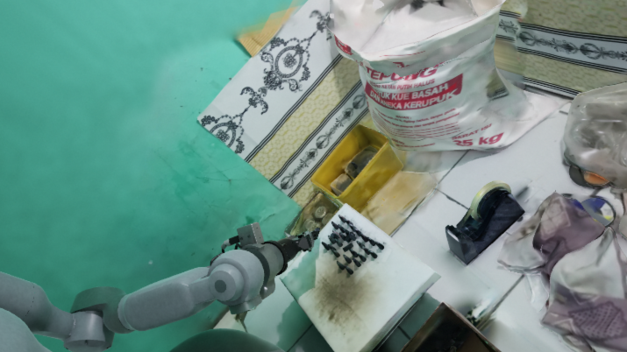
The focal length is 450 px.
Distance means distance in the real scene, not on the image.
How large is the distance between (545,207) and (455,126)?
0.841 feet

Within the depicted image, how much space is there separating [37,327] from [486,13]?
3.246 ft

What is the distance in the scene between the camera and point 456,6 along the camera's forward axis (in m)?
1.01

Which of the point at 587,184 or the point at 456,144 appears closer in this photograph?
the point at 587,184

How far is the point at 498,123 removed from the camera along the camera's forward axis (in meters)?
1.03

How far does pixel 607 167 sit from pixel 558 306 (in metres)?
0.29

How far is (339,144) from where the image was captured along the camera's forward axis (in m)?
1.26

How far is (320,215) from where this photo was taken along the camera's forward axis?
123.2 centimetres

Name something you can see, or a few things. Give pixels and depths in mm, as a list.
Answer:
- black tape dispenser (475,235): 923 mm
- yellow plastic box (382,161): 1170 mm

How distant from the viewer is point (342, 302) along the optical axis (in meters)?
0.93

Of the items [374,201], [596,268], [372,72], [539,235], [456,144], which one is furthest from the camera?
[374,201]

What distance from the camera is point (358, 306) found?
905mm

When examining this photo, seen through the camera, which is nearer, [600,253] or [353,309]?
[600,253]

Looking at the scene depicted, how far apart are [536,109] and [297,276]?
686mm

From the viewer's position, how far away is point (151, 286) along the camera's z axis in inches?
31.86

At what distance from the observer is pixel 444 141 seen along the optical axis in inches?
42.47

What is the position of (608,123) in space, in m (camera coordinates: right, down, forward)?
(0.587, -0.104, 0.887)

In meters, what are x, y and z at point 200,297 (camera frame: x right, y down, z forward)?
(-0.192, 0.207, 0.763)
